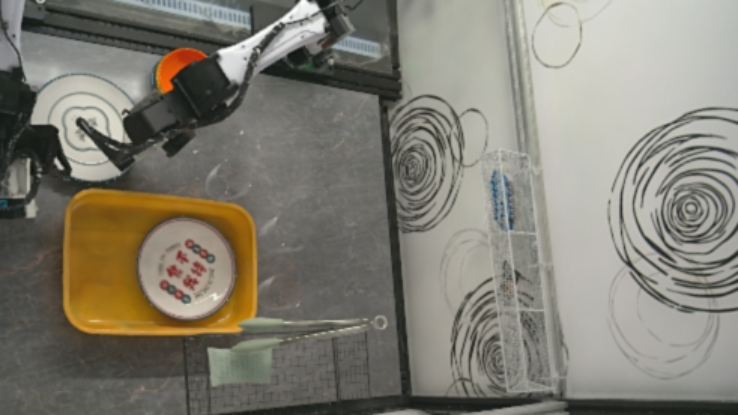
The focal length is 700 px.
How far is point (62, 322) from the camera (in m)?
1.20
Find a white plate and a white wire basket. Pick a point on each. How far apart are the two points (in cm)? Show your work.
White plate: at (172, 277), depth ≈ 131.5 cm
White wire basket: at (505, 158), depth ≈ 136.9 cm
Offset in the image plane ≈ 68.1 cm
Depth offset = 136.9 - 131.5 = 5.4 cm
Distance = √(offset in the image plane² + depth offset²) = √(68.1² + 5.4²) = 68.3 cm
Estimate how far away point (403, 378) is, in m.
1.63
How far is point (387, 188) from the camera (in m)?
1.69
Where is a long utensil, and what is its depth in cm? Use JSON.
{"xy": [248, 348], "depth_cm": 100.5}
